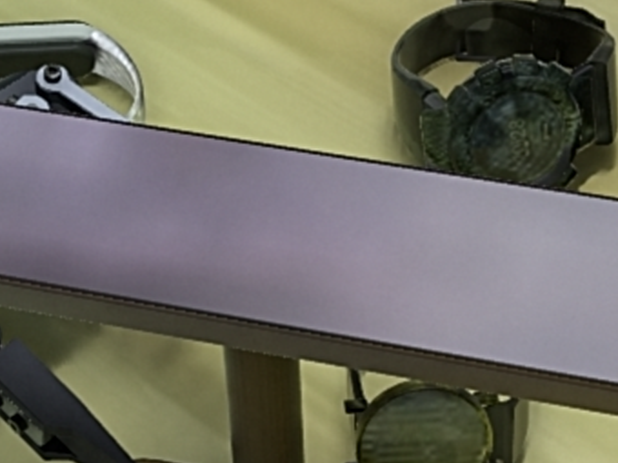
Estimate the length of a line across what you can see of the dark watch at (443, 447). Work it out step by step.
Real span ≈ 4.9 cm
Opposite edges: (351, 431), (515, 460)
Span in pixels = sqrt((515 - 351)^2 + (460 - 431)^2) = 167 px
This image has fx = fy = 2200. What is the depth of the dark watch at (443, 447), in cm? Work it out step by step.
Distance from the camera = focal length * real span / span in pixels = 2200 * 4.9 / 167 = 64.6 cm
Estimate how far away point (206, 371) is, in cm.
67.6
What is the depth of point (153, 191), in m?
0.518
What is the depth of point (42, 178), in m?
0.524
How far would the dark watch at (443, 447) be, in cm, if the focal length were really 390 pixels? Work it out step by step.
Distance from the camera = focal length * real span / span in pixels = 390 * 4.9 / 167 = 11.4 cm
